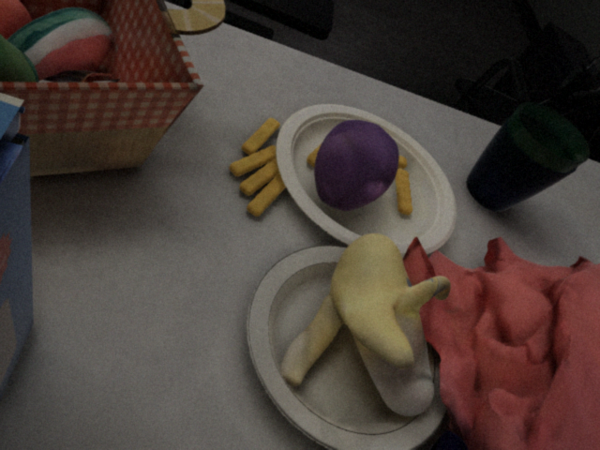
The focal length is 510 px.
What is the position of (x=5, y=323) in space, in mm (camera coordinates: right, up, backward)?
(-132, -44, -228)

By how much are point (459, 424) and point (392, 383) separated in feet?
0.165

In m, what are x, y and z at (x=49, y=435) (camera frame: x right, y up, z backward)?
(-0.132, -0.111, -0.270)

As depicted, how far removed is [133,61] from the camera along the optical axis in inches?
15.05

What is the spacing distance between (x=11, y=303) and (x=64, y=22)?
229 mm

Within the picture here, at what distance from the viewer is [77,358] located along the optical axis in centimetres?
29.7

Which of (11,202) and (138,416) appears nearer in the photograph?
(11,202)

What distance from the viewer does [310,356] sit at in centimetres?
33.7

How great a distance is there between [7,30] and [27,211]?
0.223m

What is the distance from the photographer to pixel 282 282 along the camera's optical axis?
36.2 cm

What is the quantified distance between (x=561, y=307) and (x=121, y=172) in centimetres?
33.1

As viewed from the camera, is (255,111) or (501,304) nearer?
(501,304)

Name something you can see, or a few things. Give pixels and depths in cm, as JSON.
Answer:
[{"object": "dark cup", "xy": [558, 153], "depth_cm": 51.1}, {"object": "yellow french fry", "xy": [251, 207], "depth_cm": 40.2}, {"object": "toy fry", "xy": [403, 205], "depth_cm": 46.7}, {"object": "purple toy plum", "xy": [338, 168], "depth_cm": 40.1}, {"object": "yellow toy", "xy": [364, 305], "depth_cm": 32.3}]

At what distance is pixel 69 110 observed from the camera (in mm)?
299

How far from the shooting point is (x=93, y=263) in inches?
13.15

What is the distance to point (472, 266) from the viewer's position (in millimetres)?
473

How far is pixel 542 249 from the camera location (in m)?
0.529

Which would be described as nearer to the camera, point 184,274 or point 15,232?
point 15,232
